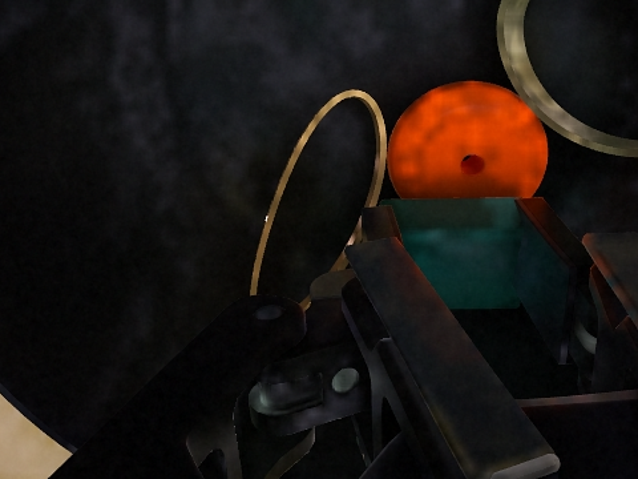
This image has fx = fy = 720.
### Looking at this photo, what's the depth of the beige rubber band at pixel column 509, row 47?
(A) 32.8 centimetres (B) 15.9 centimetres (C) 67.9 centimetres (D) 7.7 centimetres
B

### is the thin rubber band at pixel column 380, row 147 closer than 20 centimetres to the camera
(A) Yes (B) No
A

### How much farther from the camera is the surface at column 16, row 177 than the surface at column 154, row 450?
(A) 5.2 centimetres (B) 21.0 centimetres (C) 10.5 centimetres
A

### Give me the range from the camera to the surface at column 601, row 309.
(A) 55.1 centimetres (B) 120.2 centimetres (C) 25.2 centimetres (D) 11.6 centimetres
D

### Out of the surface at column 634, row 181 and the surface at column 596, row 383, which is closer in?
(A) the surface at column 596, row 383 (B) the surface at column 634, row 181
A

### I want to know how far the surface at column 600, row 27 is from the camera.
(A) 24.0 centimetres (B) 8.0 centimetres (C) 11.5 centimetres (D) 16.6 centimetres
D

